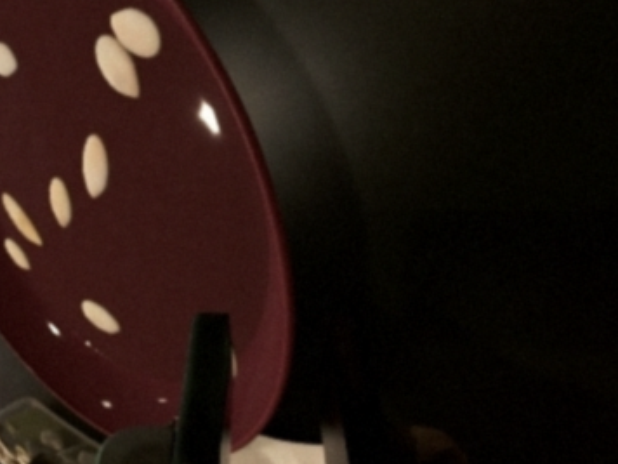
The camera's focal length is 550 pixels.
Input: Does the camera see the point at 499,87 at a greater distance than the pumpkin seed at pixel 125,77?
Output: No
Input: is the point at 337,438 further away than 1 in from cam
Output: Yes
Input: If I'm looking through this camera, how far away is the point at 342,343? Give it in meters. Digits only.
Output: 0.097
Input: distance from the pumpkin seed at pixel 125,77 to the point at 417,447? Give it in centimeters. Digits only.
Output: 10.6
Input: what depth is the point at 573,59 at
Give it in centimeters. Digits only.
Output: 8.3
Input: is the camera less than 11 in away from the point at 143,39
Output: Yes
